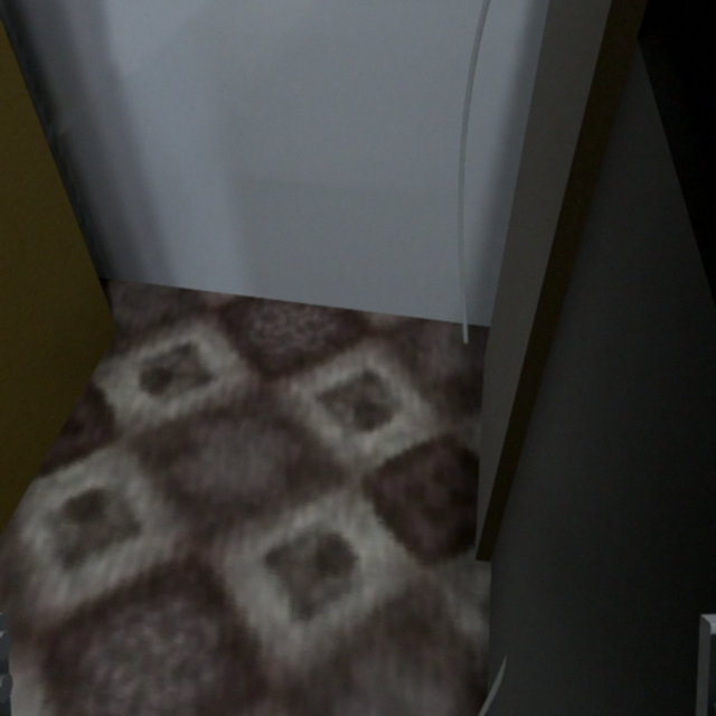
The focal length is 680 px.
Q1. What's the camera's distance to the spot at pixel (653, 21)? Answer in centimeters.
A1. 38.7 cm

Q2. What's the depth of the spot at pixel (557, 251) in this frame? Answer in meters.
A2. 0.475 m

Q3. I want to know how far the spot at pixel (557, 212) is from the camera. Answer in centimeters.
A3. 46.2 cm

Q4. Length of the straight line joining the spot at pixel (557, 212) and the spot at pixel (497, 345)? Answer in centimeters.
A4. 37.7 cm

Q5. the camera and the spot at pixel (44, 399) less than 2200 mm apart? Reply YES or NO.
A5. YES

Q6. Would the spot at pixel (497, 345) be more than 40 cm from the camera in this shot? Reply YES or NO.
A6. YES

